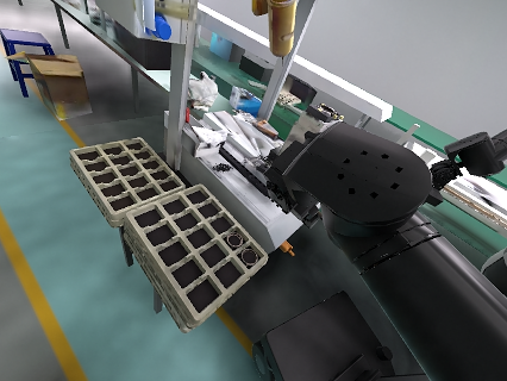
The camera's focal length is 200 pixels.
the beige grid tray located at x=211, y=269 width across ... 30.3 cm
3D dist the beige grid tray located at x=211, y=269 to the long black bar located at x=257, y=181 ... 30.1 cm
